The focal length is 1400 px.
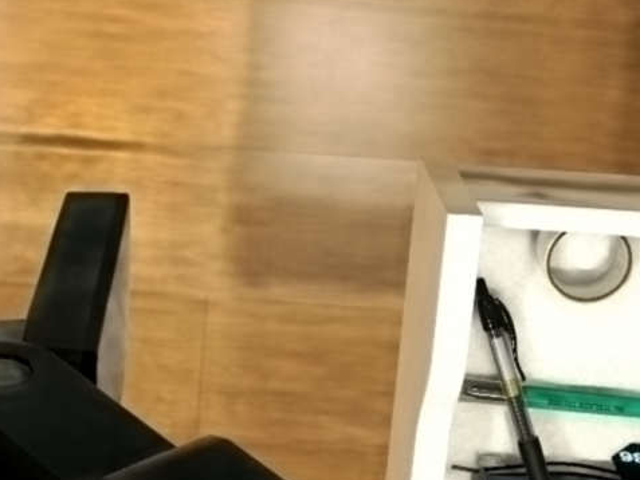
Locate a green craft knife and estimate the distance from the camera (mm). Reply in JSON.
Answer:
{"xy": [588, 401], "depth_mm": 749}

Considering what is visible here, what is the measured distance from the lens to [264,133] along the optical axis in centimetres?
120.4

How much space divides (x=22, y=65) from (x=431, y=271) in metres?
0.62

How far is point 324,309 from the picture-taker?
4.129 feet

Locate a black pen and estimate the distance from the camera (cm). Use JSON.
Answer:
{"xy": [540, 475], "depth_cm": 73.7}

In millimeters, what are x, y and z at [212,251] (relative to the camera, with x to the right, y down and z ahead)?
(-95, 10, 1236)

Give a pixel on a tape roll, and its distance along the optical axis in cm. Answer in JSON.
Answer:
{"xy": [578, 292], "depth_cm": 72.5}

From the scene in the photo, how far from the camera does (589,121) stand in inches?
47.92

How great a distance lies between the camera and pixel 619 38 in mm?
1196

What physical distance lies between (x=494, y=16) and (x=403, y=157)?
0.464 feet

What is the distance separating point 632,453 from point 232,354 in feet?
1.82

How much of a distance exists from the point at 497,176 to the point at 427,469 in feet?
0.49

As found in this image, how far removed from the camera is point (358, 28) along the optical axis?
1.18m

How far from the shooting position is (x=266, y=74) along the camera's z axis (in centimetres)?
118.8

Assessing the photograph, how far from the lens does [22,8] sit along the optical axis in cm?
115.9

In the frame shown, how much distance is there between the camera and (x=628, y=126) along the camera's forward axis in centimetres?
122.1

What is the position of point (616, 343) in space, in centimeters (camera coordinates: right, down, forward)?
(15.6, 5.5, 75.2)
